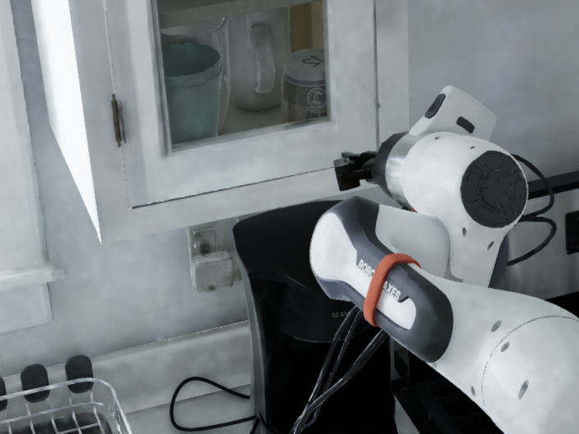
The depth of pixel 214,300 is 2.26 meters.
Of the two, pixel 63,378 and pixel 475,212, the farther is pixel 63,378.
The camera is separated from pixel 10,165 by 2.02 meters.
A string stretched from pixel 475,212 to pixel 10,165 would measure 0.82 meters.
